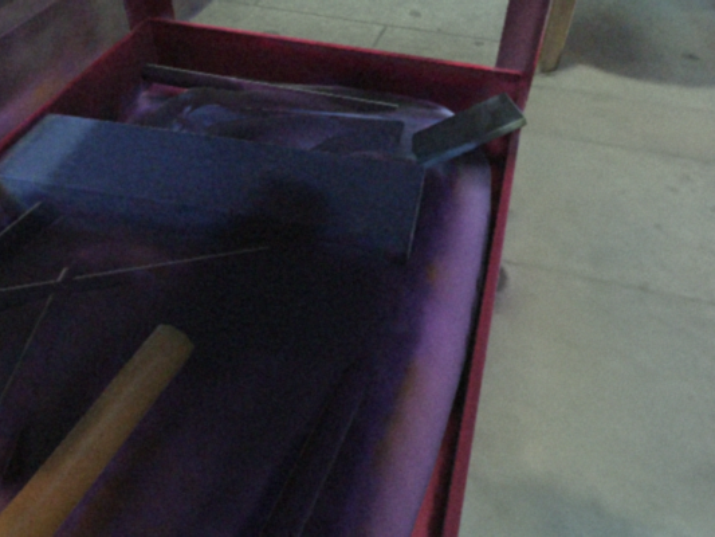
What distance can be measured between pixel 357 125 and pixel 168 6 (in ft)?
0.697

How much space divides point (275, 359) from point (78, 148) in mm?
218

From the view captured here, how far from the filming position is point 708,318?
47.5 centimetres

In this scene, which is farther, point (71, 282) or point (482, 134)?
point (482, 134)

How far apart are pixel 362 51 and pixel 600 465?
35.9 cm

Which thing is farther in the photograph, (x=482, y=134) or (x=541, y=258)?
(x=541, y=258)

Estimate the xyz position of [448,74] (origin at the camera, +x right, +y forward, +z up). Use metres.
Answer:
(0.075, 0.487, 0.160)

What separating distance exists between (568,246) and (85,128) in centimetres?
40.5

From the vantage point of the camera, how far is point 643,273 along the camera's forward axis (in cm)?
50.8

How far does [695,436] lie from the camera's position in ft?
1.327

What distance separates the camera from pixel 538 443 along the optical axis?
39.8 centimetres

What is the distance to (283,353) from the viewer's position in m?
0.312

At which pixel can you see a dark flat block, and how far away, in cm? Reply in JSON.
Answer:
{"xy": [450, 129], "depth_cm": 43.8}

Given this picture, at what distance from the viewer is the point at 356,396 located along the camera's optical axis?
299 millimetres

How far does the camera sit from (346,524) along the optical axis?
10.46 inches

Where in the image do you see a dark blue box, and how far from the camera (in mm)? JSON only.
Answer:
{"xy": [365, 220], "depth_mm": 358}

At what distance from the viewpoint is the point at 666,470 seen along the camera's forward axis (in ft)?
1.273

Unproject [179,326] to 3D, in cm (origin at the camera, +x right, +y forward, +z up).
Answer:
(-10.1, 33.1, -3.3)

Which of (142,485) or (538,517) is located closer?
(142,485)
